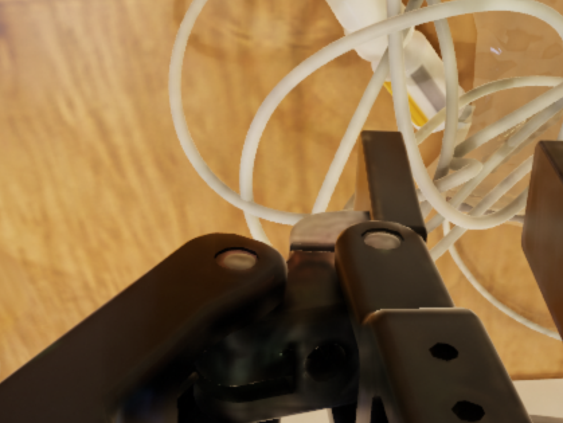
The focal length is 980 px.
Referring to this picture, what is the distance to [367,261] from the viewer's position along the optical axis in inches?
4.74

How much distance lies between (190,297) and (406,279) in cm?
2.6

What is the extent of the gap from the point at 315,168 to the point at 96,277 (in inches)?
4.57

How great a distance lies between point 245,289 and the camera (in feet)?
0.38

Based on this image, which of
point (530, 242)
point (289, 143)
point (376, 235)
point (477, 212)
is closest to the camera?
point (376, 235)

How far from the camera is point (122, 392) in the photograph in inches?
3.84

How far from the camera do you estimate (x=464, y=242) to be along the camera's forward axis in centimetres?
41.6

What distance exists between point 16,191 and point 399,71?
200mm

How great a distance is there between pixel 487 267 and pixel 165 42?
0.18 m

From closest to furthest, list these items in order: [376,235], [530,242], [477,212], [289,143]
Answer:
1. [376,235]
2. [530,242]
3. [477,212]
4. [289,143]

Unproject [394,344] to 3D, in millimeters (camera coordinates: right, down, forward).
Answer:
(11, 13, 98)

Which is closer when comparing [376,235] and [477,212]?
[376,235]

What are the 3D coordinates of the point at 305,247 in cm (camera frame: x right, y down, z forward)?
(0.3, 0.5, 13.5)

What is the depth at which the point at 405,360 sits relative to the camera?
96mm

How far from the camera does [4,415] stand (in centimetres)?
9.3

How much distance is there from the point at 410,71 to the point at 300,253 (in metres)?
0.19

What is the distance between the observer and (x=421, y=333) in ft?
0.33

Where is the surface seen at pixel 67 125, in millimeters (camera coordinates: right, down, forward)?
(-78, -31, 356)

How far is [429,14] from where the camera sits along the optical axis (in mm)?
230

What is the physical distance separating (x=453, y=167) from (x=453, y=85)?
2.1cm

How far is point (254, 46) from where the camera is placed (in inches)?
12.95
